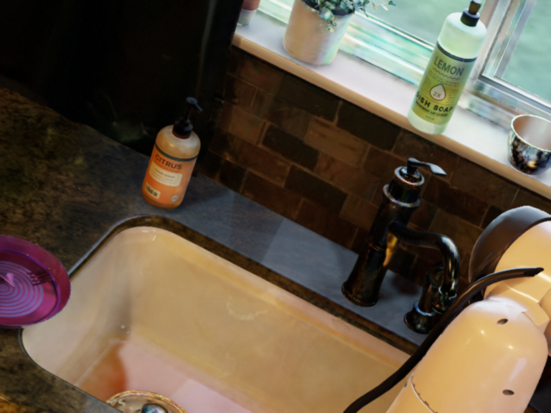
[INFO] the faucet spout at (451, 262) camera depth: 2.2 m
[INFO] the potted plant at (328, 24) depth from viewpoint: 2.3 m
